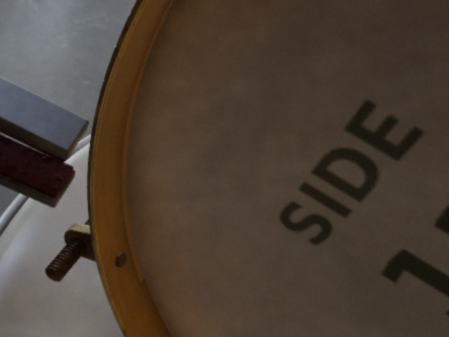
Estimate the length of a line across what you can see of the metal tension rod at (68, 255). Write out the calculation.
Real size ~ 1.6 cm
Opposite edges: (49, 278), (82, 240)
Size in pixels = sqrt((82 - 49)**2 + (278 - 240)**2) = 50 px
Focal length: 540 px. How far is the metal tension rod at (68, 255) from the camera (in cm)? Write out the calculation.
Depth = focal length * real size / size in pixels = 540 * 1.6 / 50 = 17.3 cm
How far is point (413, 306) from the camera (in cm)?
14.2
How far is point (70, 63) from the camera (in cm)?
114.9
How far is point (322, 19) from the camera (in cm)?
10.7
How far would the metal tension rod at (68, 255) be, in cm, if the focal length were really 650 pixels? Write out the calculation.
Depth = focal length * real size / size in pixels = 650 * 1.6 / 50 = 20.8 cm
